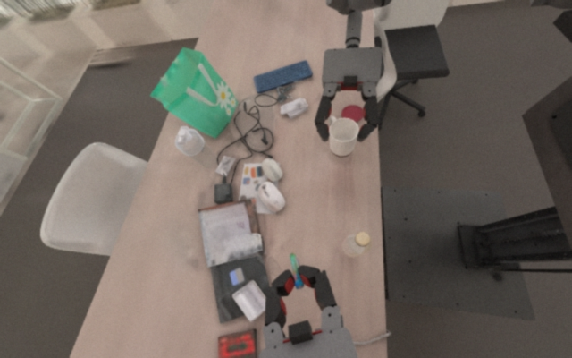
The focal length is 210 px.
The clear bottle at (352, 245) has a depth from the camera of 50.6 centimetres.
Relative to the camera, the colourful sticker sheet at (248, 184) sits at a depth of 82.1 centimetres.
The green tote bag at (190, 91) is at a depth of 73.6 centimetres.
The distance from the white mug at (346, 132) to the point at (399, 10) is 123.0 centimetres.
